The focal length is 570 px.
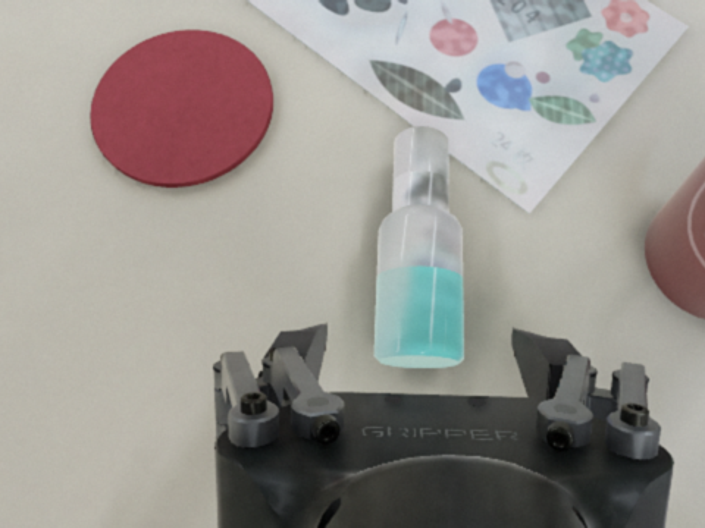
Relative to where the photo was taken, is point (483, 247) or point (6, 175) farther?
point (6, 175)

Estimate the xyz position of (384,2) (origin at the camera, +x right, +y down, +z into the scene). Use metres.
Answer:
(0.017, -0.143, 0.307)

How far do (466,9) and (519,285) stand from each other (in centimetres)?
15.6

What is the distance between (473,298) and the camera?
0.254 metres

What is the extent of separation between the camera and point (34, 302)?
0.871 ft

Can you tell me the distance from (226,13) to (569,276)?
227 mm

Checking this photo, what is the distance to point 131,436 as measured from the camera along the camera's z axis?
0.800 ft

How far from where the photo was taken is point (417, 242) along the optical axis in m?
0.225

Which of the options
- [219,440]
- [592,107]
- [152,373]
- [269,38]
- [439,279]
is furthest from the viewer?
[269,38]

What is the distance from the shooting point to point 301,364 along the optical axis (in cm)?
14.1

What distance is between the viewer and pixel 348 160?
28.0 cm

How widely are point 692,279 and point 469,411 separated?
0.146 meters

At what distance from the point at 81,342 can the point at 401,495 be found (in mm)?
219

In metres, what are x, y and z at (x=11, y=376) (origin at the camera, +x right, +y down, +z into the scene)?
(-0.148, 0.049, 0.255)

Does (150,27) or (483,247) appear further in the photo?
(150,27)

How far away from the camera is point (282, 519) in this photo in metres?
0.102

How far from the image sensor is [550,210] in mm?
265
